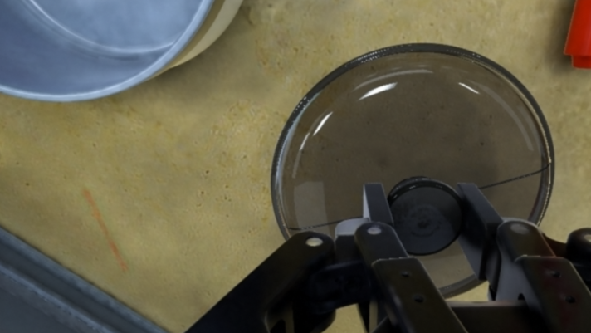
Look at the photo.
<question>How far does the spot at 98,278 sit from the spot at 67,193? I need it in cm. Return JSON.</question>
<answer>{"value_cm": 5.3}</answer>
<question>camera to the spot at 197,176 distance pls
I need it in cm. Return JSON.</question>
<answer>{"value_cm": 21.7}</answer>
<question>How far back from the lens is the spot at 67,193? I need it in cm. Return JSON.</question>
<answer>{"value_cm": 22.7}</answer>
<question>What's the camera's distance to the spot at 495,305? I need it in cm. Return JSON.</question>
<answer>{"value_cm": 9.2}</answer>
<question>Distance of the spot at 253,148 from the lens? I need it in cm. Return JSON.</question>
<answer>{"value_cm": 20.9}</answer>
